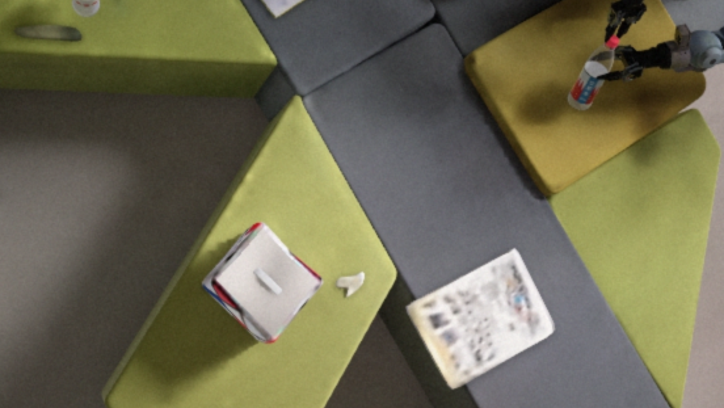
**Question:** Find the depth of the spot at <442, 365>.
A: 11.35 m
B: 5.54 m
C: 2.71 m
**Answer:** C

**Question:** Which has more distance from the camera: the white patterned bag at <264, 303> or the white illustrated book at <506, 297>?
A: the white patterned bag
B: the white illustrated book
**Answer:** B

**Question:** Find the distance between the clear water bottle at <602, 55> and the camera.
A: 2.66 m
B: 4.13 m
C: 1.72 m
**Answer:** A

